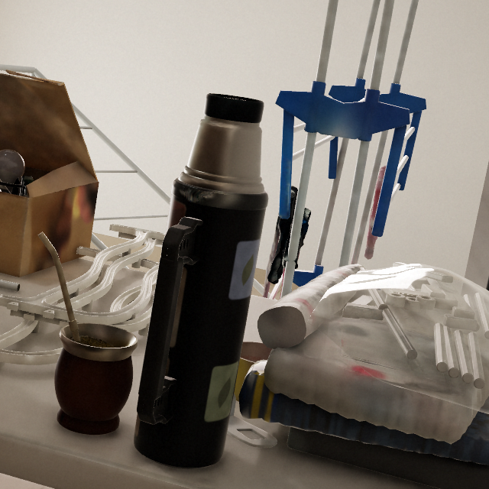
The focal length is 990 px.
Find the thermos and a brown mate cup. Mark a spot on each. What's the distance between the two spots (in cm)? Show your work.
Thermos: pixel (218, 231), depth ≈ 89.0 cm
Brown mate cup: pixel (101, 361), depth ≈ 96.3 cm
Offset across the image ≈ 16.8 cm
Depth offset = 96.3 - 89.0 = 7.3 cm
Straight-line distance = √(offset across the image² + depth offset²) = √(16.8² + 7.3²) = 18.3 cm
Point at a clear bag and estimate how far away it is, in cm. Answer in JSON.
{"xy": [392, 319], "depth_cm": 98.0}
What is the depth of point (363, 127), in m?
1.717
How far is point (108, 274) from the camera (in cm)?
149.3
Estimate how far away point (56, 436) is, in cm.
97.1
